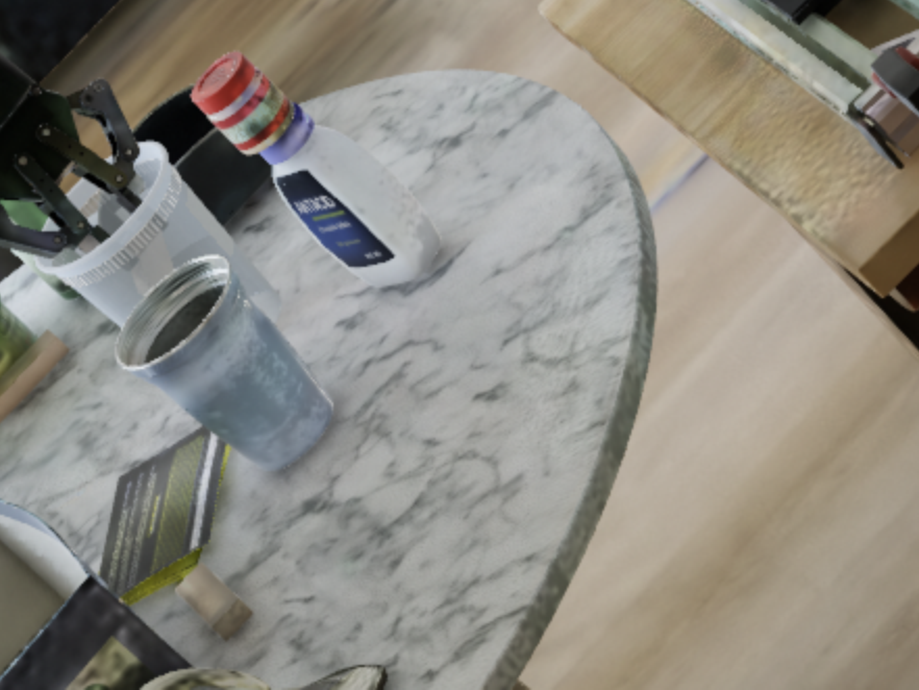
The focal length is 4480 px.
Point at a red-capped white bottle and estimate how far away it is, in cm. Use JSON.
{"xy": [378, 232], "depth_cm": 287.2}
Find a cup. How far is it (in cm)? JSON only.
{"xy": [280, 415], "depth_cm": 281.4}
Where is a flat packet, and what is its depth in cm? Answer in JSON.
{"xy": [180, 505], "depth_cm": 289.1}
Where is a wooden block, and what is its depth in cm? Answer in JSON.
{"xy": [44, 355], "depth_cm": 318.7}
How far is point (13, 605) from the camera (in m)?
2.902
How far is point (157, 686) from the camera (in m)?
2.549
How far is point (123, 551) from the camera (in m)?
2.900
